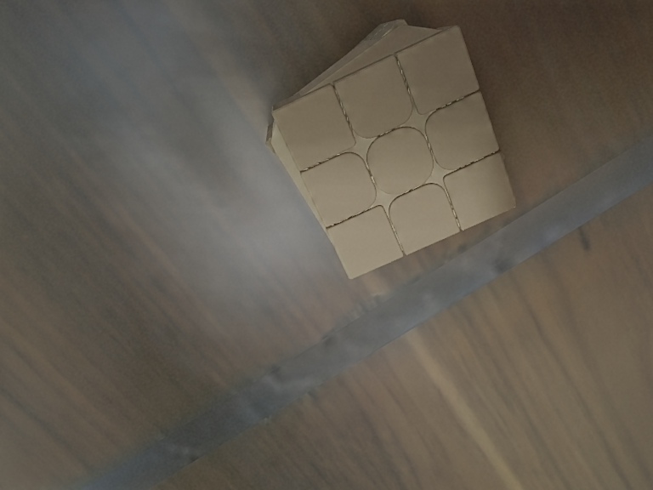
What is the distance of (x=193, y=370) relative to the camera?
233 mm

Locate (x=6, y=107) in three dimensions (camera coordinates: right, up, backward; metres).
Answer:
(-0.112, 0.048, -0.192)

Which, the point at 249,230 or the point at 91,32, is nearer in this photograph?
the point at 91,32

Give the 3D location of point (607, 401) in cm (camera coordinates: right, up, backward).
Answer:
(13.2, -7.4, -25.7)

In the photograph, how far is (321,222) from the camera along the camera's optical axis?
16.5cm

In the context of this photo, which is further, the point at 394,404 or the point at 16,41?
the point at 394,404

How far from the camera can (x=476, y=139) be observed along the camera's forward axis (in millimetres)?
154

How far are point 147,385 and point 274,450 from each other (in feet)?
0.212

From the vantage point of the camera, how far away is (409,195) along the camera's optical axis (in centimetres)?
15.8

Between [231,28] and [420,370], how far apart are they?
6.26 inches

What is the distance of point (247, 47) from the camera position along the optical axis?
7.55 inches

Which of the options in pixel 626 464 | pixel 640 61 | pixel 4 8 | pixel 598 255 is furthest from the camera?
pixel 626 464

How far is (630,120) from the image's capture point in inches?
8.35

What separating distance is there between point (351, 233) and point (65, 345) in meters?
0.138

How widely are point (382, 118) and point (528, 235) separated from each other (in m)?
0.105

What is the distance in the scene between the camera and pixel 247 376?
236mm

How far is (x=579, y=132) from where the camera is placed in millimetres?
212
